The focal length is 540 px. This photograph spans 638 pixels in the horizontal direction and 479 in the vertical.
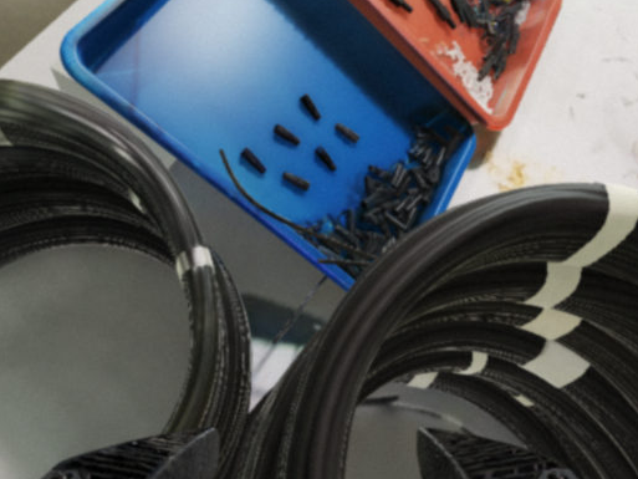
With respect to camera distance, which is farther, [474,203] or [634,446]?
[634,446]

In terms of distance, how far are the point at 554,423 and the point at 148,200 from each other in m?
0.321

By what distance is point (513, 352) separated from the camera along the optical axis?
12.86 inches

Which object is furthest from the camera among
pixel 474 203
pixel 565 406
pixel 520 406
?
pixel 520 406

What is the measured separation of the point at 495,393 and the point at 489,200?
27.0cm

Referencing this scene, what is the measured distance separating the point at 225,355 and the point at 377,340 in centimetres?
17.9

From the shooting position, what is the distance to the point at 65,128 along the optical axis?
1.085 ft

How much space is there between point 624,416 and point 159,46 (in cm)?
41.3

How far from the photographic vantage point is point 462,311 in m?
0.285

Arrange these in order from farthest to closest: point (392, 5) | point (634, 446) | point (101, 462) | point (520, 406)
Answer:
point (392, 5), point (520, 406), point (634, 446), point (101, 462)

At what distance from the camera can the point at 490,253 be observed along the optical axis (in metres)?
0.211

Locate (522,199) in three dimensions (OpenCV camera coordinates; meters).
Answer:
(0.077, -0.015, 0.203)

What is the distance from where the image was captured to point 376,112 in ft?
1.720

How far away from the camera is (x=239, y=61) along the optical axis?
46.1 cm

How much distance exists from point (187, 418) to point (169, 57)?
28.8cm

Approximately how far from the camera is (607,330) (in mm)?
275

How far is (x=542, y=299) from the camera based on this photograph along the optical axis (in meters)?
0.262

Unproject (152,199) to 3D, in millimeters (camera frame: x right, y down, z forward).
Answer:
(-98, -23, 323)

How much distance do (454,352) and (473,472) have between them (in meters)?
0.236

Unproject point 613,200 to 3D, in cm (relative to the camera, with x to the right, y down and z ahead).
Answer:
(11.5, -1.5, 20.8)

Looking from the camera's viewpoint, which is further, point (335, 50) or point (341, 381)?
point (335, 50)

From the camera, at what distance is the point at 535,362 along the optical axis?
328 millimetres

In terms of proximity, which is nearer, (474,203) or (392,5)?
(474,203)
